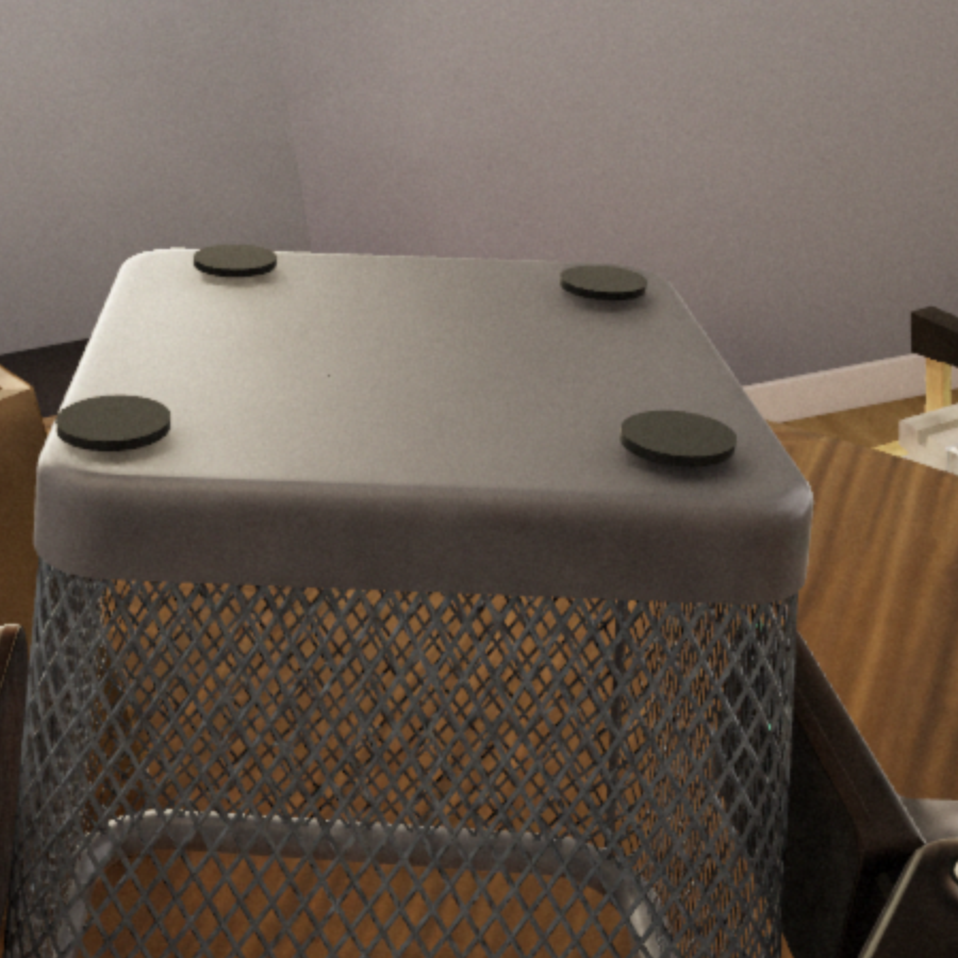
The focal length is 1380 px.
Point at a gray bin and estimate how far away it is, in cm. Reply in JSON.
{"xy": [467, 431], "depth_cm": 12.8}
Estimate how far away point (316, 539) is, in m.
0.117
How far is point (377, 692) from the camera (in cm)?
12.2
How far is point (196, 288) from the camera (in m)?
0.163
